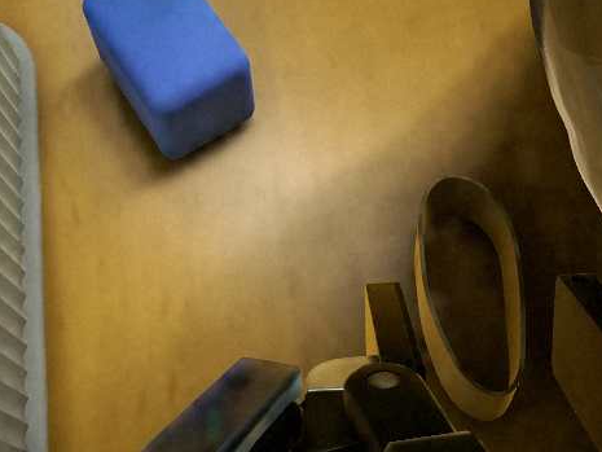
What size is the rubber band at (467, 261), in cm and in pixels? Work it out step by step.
Physical span ≈ 5.9 cm
Edge pixels: (459, 174), (483, 420)
Apparent span = sqrt((483 - 459)^2 + (420 - 174)^2) = 247 px
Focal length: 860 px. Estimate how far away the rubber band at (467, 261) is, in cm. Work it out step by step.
Distance = focal length * physical span / apparent span = 860 * 5.9 / 247 = 20.5 cm
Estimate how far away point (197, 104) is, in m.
0.212
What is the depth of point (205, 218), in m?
0.223
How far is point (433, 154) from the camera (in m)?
0.228
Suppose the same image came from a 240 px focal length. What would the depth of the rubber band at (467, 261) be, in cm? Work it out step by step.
Distance = focal length * physical span / apparent span = 240 * 5.9 / 247 = 5.7 cm
